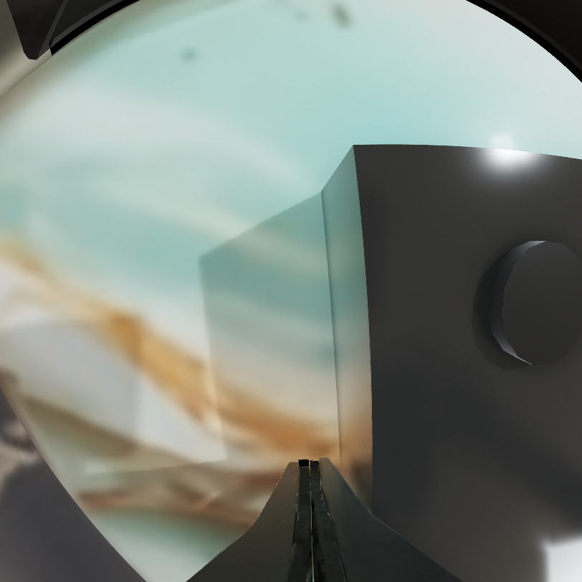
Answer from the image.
The estimated depth of the spot at (558, 522) from the camera is 65 mm.
Of the pair the spot at (476, 503) and the spot at (58, 24), the one farther out is the spot at (476, 503).
The depth at the spot at (378, 387) is 59 mm.
